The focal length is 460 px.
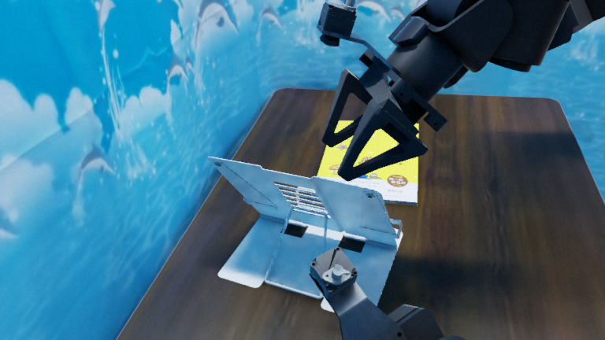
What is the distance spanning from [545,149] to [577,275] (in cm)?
28.8

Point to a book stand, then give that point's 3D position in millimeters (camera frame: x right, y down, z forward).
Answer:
[325, 234], at (29, 79, 563)

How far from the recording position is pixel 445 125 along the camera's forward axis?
0.87 meters

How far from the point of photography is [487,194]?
2.277 feet

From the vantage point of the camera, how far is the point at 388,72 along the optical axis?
1.301ft

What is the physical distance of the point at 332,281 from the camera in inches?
12.19

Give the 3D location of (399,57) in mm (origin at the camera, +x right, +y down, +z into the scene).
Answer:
(87, -101, 408)

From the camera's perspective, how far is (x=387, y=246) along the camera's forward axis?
615 millimetres

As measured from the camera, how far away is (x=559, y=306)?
52.3 cm

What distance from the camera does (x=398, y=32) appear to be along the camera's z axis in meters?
0.43

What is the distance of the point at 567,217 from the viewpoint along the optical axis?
641 millimetres

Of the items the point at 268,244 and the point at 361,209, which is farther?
the point at 268,244

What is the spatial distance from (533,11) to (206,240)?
0.49m

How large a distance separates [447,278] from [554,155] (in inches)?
13.70

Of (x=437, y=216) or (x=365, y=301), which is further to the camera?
(x=437, y=216)

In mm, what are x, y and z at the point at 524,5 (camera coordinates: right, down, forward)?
(186, -138, 383)

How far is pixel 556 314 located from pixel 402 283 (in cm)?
17.2

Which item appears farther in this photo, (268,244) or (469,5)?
(268,244)
